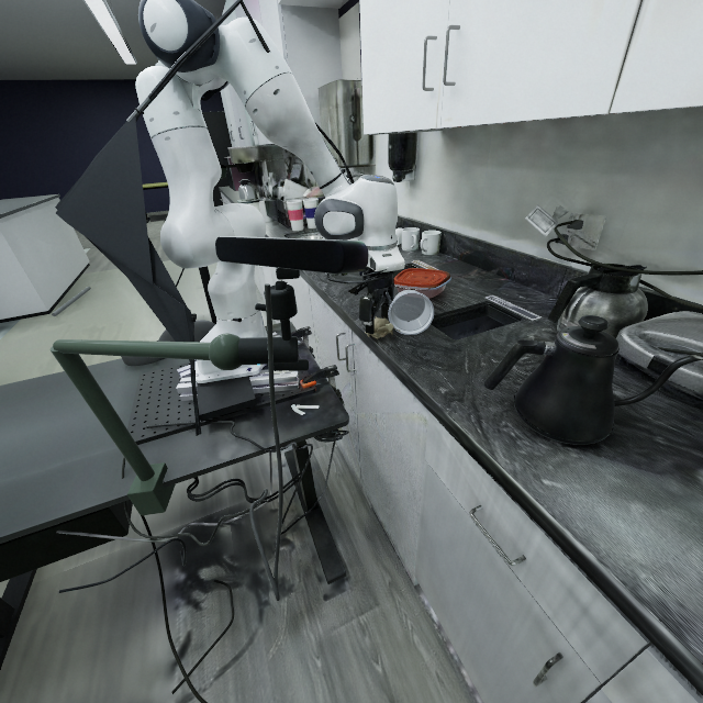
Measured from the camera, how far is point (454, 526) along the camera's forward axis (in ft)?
2.400

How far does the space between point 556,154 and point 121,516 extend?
144.3 centimetres

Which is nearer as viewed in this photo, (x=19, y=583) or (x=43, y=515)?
(x=43, y=515)

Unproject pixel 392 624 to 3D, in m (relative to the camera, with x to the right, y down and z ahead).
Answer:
(0.131, 0.866, 1.055)

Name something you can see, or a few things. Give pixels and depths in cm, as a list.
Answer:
- door [481,582]: 68.3 cm
- drawer [555,570]: 47.5 cm
- black gooseneck kettle [576,388]: 51.1 cm
- translucent plastic tub [408,304]: 92.4 cm

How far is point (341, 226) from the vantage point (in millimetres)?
701

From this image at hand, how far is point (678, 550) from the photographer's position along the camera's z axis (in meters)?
0.403

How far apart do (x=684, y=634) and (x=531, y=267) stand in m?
0.954

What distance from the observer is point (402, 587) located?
44.92 inches

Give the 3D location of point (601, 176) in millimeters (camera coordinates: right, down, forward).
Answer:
(633, -444, 842)

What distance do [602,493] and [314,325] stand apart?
118.9cm

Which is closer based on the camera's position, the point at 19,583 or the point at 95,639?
the point at 95,639

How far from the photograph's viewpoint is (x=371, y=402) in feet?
3.429

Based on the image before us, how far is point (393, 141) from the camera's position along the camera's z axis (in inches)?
56.23

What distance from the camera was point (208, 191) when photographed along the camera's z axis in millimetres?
674

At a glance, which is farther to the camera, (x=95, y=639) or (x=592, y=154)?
(x=95, y=639)

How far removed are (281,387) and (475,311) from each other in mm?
625

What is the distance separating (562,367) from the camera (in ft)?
1.697
